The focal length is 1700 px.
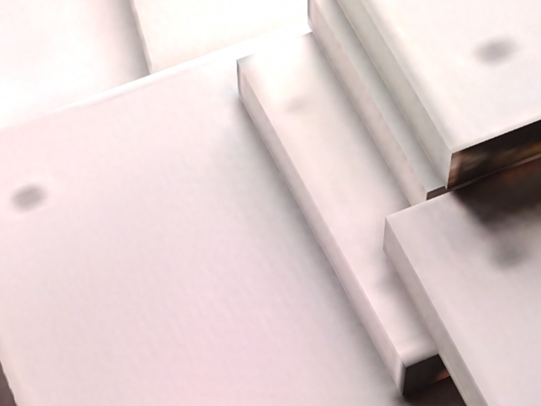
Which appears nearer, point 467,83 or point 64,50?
point 467,83

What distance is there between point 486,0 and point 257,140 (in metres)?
0.085

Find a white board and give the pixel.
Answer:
[322,145]

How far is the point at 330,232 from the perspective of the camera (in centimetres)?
47.3

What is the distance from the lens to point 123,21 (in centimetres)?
57.8

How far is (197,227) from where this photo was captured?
49.4 cm

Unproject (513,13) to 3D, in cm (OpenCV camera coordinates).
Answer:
(6.7, -5.2, 46.5)

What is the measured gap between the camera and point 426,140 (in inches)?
18.03

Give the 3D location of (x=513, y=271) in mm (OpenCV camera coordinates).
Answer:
(63, 18, 443)

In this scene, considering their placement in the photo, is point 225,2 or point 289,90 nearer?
point 289,90

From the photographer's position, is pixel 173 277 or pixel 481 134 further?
pixel 173 277

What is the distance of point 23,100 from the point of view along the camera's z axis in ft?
1.845

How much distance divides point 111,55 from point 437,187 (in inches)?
6.19

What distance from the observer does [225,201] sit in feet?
1.635

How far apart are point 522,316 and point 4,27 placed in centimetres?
22.8

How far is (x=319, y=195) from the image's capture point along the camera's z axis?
0.478 metres

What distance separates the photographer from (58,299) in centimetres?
48.2

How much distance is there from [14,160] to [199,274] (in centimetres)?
6.8
